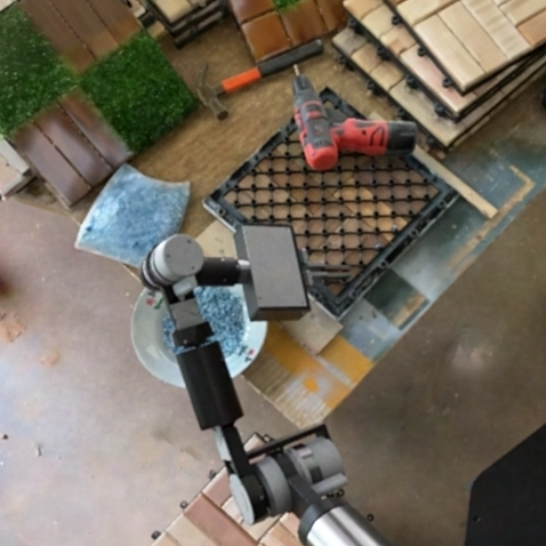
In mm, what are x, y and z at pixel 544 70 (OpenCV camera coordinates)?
(494, -368, 1397)

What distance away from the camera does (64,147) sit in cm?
135.6

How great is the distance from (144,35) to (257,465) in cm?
76.3

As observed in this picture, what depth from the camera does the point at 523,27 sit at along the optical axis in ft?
4.274

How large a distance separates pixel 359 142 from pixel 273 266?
0.291m

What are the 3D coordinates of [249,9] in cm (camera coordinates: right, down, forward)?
(-3.6, -45.7, 142.0)

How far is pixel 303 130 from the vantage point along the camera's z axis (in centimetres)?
131.0

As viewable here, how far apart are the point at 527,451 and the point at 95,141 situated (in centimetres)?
106.5

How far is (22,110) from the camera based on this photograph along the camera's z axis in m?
1.332

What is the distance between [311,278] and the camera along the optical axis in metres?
1.172

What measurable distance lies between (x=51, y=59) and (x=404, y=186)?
60.9 cm

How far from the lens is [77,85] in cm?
135.2

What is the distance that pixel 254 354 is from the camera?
121.6 cm

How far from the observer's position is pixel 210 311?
1.271 m

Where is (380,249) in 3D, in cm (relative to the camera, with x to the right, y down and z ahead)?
(18.0, -3.9, 127.6)

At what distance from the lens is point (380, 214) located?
4.278 ft

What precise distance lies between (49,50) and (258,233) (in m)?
0.476
